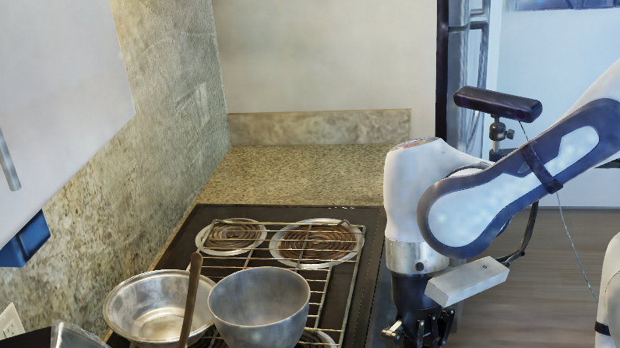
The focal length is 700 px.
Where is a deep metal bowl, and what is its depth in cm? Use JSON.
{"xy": [267, 325], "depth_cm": 124.1}
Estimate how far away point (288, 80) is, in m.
2.190
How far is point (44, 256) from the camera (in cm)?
128.6
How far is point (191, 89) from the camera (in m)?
1.971
